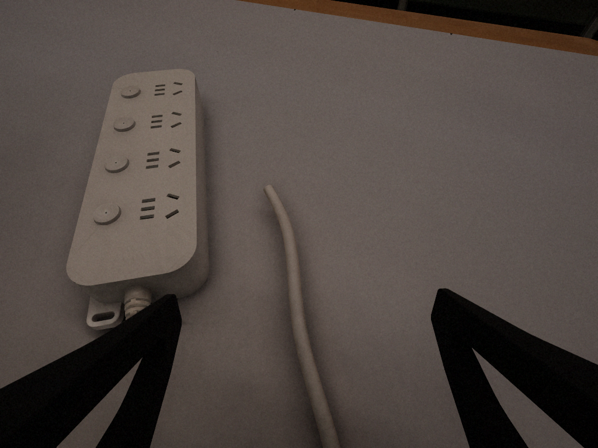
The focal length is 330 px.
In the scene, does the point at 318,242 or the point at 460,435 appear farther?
the point at 318,242

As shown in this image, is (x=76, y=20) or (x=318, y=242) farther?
(x=76, y=20)

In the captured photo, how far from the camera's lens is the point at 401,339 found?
7.01 inches

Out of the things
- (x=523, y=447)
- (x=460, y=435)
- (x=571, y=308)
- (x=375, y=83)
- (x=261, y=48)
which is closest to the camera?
(x=523, y=447)

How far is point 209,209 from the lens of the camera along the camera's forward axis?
0.759 feet

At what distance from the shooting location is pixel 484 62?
353 mm

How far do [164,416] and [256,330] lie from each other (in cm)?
5.8

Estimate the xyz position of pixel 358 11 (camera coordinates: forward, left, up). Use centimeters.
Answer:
(47.3, -8.7, 30.9)

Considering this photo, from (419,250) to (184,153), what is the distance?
0.169 metres

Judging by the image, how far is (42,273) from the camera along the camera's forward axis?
0.201 metres

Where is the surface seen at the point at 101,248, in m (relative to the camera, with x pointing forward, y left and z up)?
(0.175, 0.106, -0.013)

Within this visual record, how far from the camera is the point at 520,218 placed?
0.228 meters

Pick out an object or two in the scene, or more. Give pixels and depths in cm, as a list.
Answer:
- white power strip [129, 190]: 20.0 cm

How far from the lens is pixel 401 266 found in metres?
0.205

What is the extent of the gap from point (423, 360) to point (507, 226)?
116 mm

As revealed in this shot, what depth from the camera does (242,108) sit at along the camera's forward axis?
30.3cm

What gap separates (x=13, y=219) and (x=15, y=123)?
11.8 cm

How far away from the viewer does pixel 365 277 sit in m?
0.200
